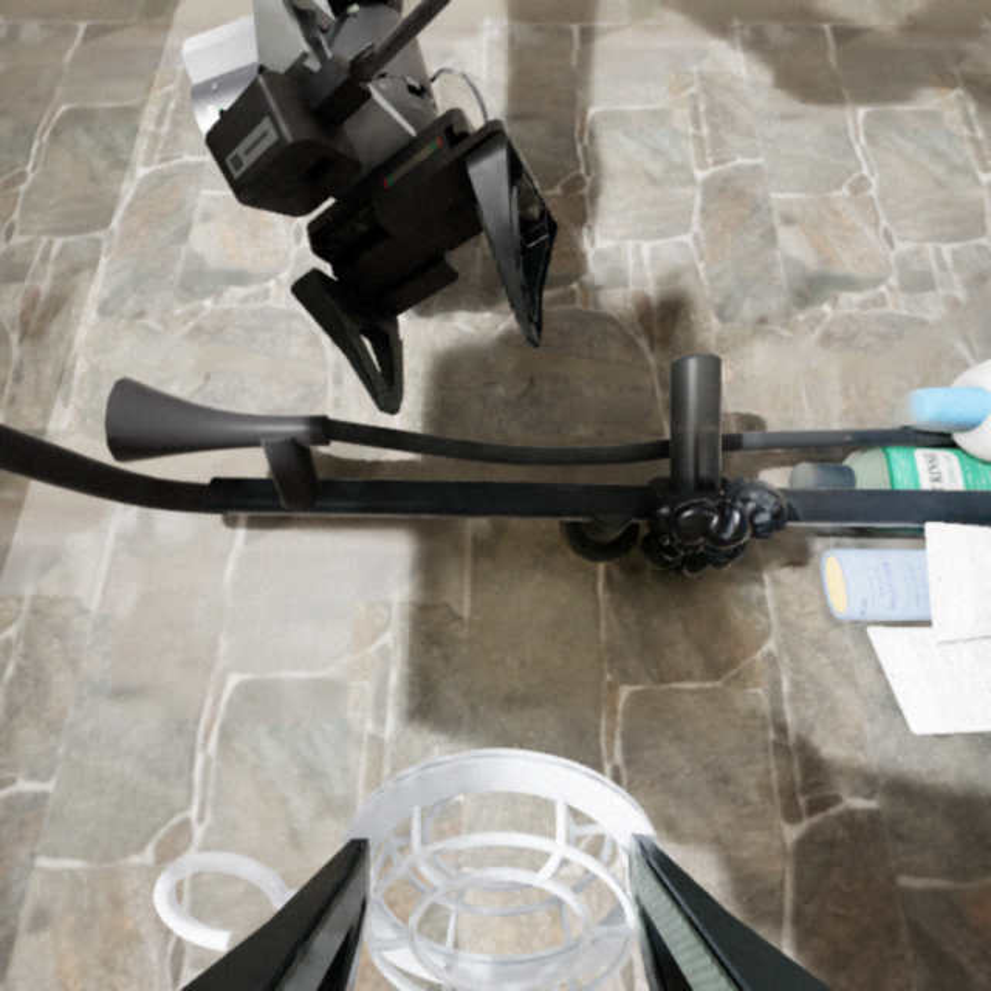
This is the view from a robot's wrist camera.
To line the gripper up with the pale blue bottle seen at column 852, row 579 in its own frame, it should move 26.6 cm right and 1.5 cm up.
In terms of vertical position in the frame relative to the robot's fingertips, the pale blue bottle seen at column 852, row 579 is further up.
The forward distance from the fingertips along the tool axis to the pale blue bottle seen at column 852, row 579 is 22.3 cm.
